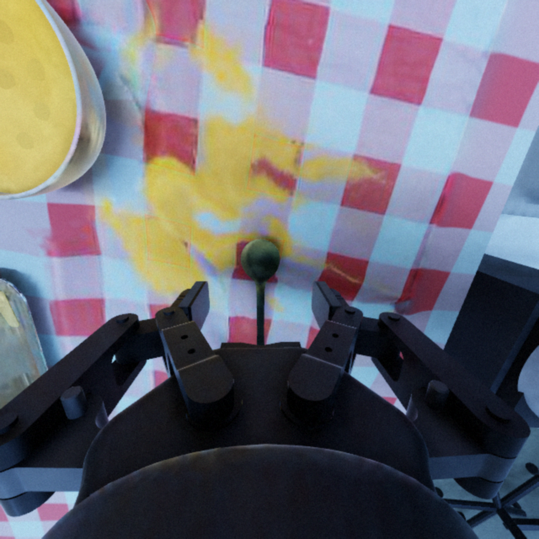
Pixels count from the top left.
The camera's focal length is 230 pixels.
gripper advance to level with the dark spoon = 5.6 cm.
Image-frame vertical shift to point the jaws at the beige bowl @ [73, 168] = Up.
fingertip-to-beige bowl @ [73, 168] lateral offset = Left by 11.0 cm.
fingertip aim correction toward point [382, 199] = Right by 10.4 cm / up by 5.9 cm.
point [65, 181] separation from fingertips = 14.0 cm.
